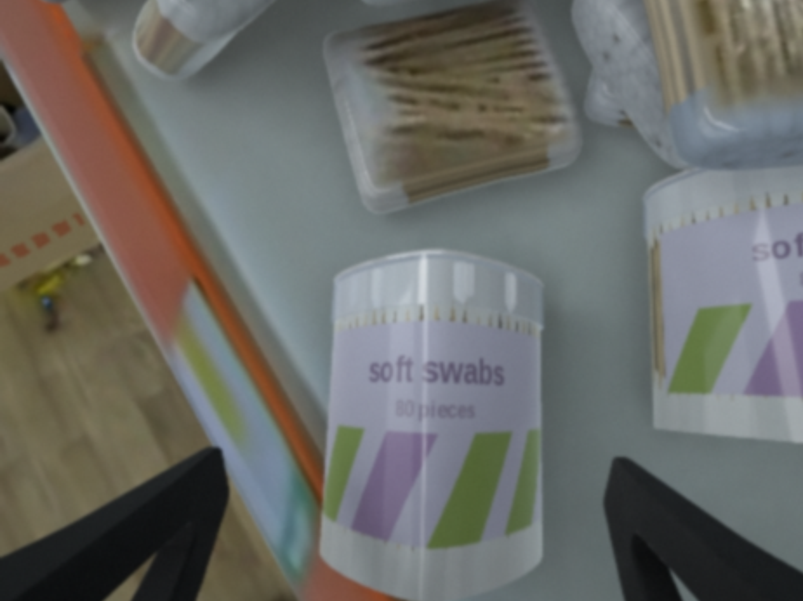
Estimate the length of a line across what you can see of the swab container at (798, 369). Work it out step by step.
Physical size ~ 6.2 cm
Opposite edges: (764, 194), (773, 439)
Apparent size = sqrt((773 - 764)**2 + (439 - 194)**2) = 245 px
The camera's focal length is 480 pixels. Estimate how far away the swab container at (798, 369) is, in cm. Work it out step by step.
Distance = focal length * physical size / apparent size = 480 * 6.2 / 245 = 12.1 cm
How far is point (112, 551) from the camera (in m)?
0.068
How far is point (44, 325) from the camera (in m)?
1.153
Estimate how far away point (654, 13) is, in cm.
11.7
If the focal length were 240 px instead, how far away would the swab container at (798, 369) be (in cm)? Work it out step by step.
Distance = focal length * physical size / apparent size = 240 * 6.2 / 245 = 6.1 cm
